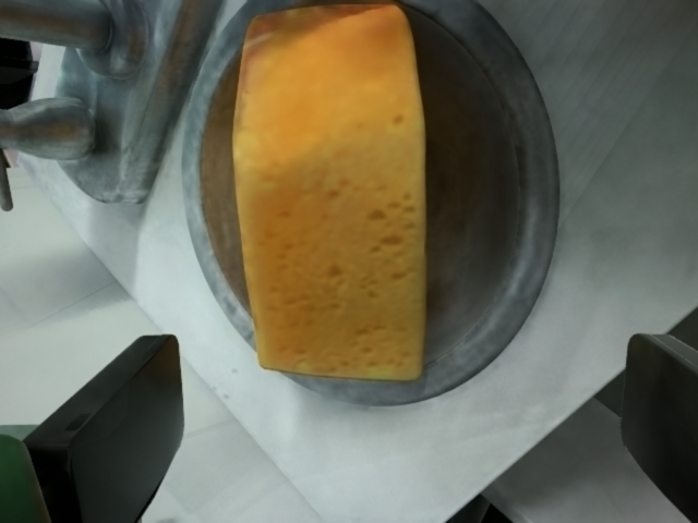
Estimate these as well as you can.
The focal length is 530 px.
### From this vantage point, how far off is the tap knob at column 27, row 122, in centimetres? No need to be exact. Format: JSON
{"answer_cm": 22}

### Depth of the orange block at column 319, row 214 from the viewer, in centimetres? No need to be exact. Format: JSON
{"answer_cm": 15}

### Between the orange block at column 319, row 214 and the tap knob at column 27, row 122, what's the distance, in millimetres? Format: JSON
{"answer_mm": 149}

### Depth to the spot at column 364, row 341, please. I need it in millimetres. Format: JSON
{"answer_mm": 177}

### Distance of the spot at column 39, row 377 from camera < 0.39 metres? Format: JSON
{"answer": true}

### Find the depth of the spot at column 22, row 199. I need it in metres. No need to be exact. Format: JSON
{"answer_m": 0.30}

